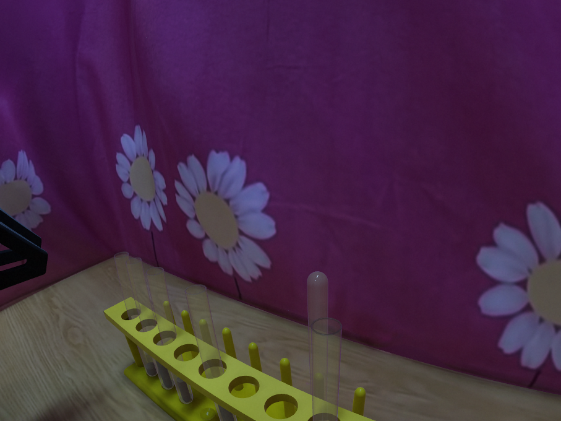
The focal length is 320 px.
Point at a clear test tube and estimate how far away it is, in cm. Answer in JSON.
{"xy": [328, 382], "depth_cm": 15.5}
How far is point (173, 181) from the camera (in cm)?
41.6
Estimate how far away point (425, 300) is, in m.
0.34
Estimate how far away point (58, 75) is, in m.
0.40
